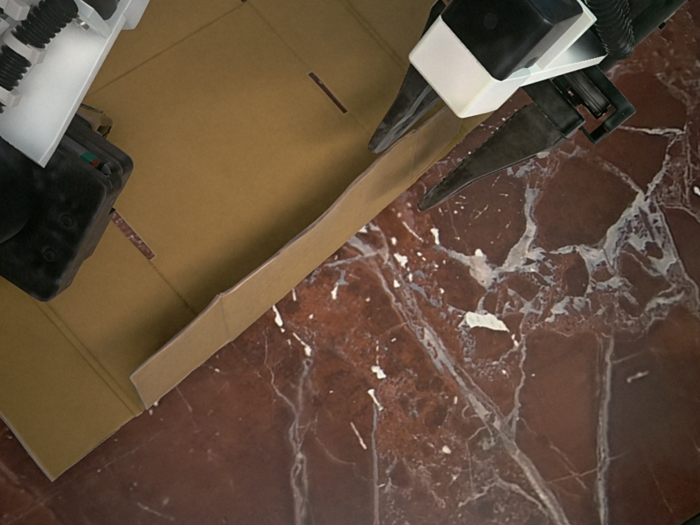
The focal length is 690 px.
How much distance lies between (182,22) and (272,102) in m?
0.069

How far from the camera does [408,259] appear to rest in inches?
15.76

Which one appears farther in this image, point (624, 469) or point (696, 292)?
point (696, 292)

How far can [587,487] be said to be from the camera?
39.1cm

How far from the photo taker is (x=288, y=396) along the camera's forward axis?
0.356 m

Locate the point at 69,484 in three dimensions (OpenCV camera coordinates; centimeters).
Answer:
(-12.8, 10.1, 31.5)

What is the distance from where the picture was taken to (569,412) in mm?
402

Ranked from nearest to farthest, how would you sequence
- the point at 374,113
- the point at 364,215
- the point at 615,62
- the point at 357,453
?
the point at 615,62
the point at 357,453
the point at 364,215
the point at 374,113

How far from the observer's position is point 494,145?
0.307 meters

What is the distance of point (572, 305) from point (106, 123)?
0.939 feet

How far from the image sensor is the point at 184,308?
35.2 cm

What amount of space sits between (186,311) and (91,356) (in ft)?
0.164

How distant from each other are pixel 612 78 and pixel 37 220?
0.395m

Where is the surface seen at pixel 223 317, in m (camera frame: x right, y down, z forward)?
(-0.060, 0.027, 0.330)

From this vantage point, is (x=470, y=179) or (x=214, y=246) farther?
(x=214, y=246)

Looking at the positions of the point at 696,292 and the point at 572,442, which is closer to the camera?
the point at 572,442

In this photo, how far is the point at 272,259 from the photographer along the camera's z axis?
1.070ft

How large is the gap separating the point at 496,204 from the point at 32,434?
0.285 m

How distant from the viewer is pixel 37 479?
31.2 cm

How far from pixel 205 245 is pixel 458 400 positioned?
16.2cm

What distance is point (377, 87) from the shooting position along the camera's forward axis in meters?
0.427

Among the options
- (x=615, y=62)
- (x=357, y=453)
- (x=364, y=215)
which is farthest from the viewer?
(x=364, y=215)

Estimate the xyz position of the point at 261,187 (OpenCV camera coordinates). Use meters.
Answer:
(-0.049, -0.042, 0.384)
